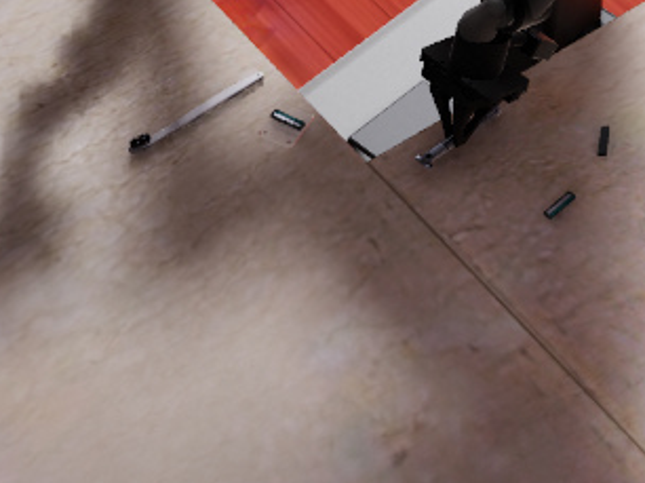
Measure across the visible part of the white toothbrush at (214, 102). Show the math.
Physical span: about 17.8 cm
Edges: (128, 149), (263, 76)
Span in the image = sqrt((263 - 128)^2 + (149 - 76)^2) = 153 px
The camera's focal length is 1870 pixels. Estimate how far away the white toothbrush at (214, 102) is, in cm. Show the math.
Depth = focal length * physical span / span in the image = 1870 * 17.8 / 153 = 217.6 cm
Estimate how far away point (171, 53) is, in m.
2.150
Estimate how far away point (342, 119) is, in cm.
261.6
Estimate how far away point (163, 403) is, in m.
1.847
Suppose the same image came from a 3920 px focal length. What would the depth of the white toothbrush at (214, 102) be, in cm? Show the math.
Depth = focal length * physical span / span in the image = 3920 * 17.8 / 153 = 456.1 cm
